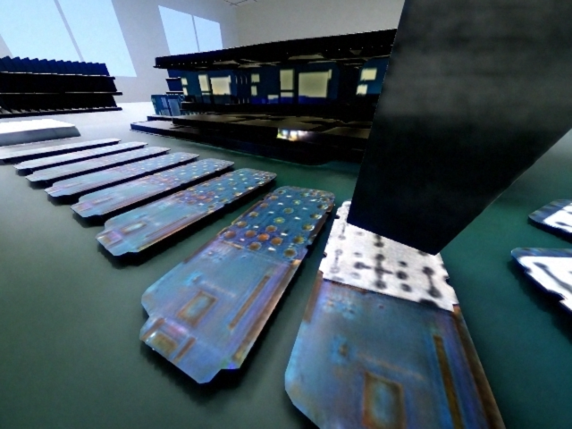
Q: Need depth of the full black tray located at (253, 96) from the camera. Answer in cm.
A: ~27.7 cm
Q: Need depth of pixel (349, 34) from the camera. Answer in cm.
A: ~16.5 cm
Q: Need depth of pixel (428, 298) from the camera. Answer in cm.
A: ~7.0 cm
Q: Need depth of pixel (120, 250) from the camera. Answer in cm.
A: ~9.3 cm
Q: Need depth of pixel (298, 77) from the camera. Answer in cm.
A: ~23.5 cm
